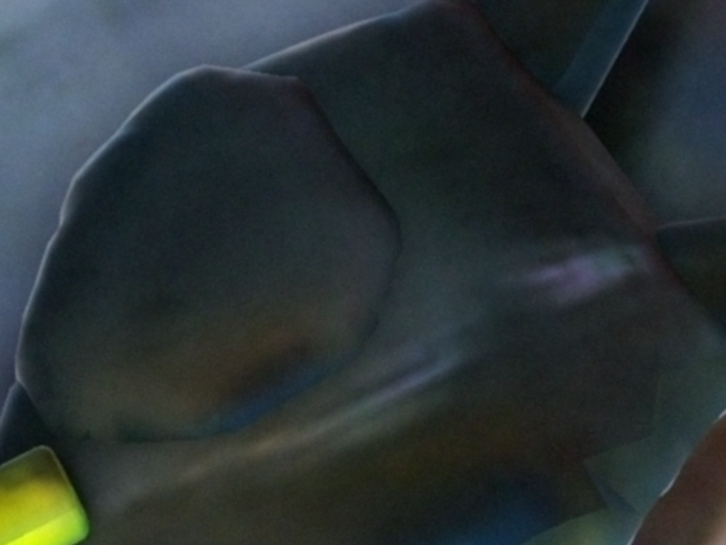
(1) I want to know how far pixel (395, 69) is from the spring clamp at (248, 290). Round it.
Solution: 0.03 m
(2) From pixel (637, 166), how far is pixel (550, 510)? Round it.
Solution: 0.06 m
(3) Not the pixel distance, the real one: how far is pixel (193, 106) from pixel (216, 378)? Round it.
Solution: 0.03 m
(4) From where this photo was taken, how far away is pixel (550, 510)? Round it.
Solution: 0.31 m
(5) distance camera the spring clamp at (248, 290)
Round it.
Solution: 0.32 m
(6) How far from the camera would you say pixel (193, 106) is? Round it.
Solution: 0.33 m
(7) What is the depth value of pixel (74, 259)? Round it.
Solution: 0.32 m
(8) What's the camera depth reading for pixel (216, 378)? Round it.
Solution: 0.31 m
